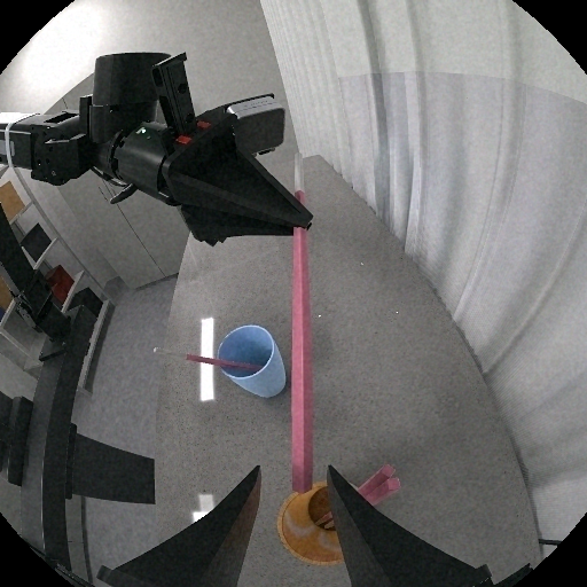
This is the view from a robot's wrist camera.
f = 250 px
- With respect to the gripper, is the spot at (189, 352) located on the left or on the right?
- Left.
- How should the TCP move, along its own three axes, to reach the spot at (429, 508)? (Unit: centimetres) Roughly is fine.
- Move 17 centimetres to the right, 21 centimetres down and 6 centimetres forward.
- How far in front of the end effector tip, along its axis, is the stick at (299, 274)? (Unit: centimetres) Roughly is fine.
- 5 centimetres.
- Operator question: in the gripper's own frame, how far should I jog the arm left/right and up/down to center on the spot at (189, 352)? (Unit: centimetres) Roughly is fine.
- The in-plane displacement from the gripper axis to the spot at (189, 352) amounts to 20 centimetres to the left and 11 centimetres down.
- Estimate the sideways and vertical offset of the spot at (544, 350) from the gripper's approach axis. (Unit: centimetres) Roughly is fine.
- 31 centimetres to the right, 1 centimetre down.
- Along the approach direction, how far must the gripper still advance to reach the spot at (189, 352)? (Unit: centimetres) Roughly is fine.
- 34 centimetres.
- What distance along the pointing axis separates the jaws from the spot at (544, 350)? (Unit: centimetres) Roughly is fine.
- 10 centimetres.
